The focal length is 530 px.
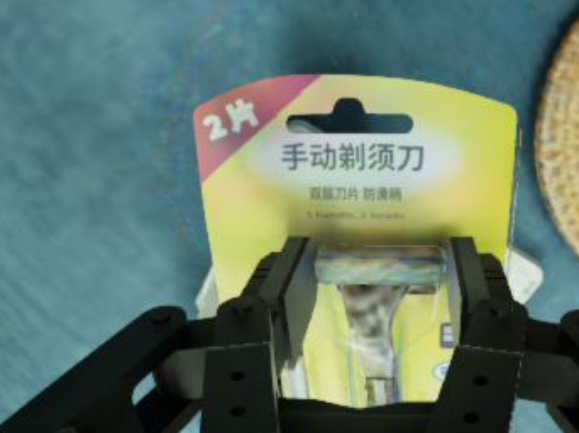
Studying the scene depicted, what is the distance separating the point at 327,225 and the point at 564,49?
0.365ft

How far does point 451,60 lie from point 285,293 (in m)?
0.120

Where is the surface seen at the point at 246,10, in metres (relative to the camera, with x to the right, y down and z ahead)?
(-0.020, -0.081, 0.201)

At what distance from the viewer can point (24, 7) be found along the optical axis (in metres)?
0.221

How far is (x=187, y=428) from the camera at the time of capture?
0.995 feet

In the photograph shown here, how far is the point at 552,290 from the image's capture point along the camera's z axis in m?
0.220

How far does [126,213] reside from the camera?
25.1 centimetres

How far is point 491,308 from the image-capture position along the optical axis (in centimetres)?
10.4

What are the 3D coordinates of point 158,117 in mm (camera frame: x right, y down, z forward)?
(-59, -42, 228)

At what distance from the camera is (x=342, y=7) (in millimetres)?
193

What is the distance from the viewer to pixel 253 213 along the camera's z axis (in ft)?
0.538

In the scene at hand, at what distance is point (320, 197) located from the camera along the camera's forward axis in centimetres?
15.6

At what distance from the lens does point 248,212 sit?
16.4cm

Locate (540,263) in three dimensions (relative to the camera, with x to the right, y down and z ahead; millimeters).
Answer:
(111, 21, 216)

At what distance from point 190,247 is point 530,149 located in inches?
6.26
